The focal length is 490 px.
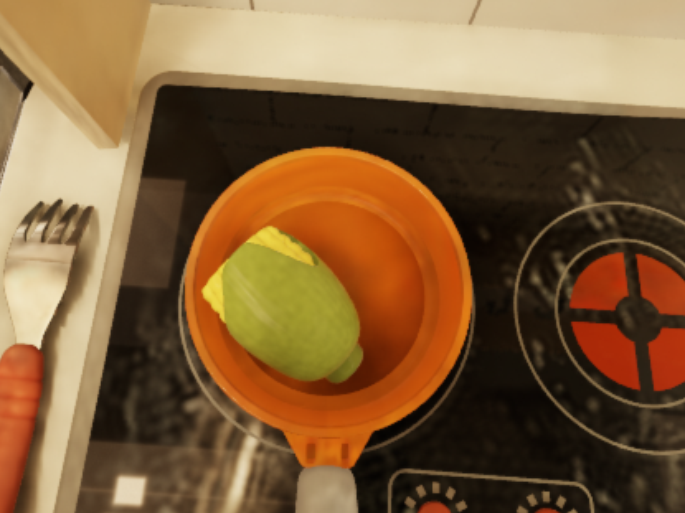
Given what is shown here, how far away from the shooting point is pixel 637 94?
0.21m

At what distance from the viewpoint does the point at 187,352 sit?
17.1cm

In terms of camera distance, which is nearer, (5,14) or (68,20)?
(5,14)

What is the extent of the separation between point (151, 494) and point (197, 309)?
0.06 metres

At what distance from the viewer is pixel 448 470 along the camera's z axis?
0.547 ft

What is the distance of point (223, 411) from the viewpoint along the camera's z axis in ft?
0.55

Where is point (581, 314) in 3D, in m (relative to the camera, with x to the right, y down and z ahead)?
(0.087, 0.020, 0.181)

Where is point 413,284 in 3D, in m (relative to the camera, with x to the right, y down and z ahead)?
(0.026, 0.010, 0.179)

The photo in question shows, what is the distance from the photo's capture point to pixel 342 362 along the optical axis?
0.488 ft

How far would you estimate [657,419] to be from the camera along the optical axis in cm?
17.4

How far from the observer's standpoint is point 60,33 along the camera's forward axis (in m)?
0.14

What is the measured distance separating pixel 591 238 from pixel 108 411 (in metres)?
0.18

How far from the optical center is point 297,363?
0.14m

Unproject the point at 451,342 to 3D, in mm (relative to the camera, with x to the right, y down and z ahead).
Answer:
(33, 26, 153)

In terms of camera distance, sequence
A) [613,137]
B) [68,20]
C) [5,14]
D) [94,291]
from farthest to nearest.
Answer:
[613,137], [94,291], [68,20], [5,14]

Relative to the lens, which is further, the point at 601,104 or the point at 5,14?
the point at 601,104

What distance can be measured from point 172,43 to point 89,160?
6.3cm

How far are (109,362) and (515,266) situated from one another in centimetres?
14.9

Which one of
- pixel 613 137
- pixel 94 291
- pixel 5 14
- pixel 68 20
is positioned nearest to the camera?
pixel 5 14

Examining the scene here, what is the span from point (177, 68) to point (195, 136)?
3.7 cm

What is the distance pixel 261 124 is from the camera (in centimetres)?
19.4

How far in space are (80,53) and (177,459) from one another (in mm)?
137
